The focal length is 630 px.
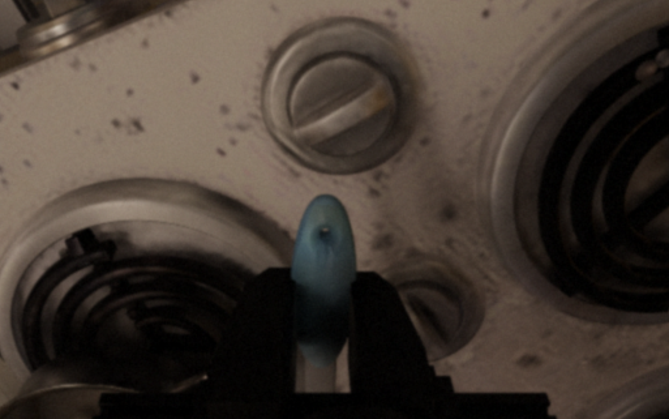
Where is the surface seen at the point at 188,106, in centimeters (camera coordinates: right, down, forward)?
(-5.0, -3.5, 21.6)

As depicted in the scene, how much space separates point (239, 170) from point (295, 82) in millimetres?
42

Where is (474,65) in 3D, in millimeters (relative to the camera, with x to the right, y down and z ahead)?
(46, -47, 212)

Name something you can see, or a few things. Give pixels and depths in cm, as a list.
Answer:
- hob knob [344, 89]: 20.3 cm

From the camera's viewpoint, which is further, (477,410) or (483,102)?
(483,102)

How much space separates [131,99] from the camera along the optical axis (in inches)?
8.44

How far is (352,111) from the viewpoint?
19.7 centimetres

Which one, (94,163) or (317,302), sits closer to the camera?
(317,302)

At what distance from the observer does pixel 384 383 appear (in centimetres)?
13.0

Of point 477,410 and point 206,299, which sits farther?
point 206,299

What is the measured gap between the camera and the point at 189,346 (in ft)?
0.829

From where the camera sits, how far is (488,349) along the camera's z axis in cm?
27.2

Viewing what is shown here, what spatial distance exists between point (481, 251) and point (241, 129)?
103 millimetres

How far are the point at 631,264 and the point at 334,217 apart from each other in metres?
0.137

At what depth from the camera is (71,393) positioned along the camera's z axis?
0.252m

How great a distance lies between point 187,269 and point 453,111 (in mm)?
109

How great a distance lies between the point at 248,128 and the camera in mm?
221

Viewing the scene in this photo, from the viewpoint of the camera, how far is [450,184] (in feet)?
0.766
